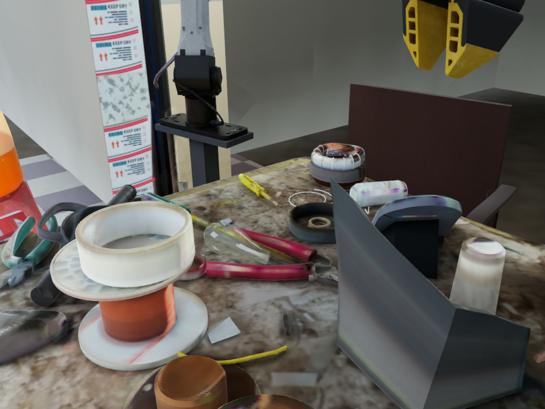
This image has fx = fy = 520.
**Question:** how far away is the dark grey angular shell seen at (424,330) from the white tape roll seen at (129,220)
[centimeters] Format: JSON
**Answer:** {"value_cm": 28}

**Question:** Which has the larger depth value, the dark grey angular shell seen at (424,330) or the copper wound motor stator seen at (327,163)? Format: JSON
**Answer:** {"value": "copper wound motor stator"}

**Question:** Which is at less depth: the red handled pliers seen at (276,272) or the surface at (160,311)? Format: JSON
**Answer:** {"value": "surface at (160,311)"}

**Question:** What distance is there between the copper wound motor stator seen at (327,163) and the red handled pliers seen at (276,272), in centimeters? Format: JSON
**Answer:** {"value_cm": 27}

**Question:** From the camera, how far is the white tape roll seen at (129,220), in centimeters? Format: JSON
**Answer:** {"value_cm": 49}

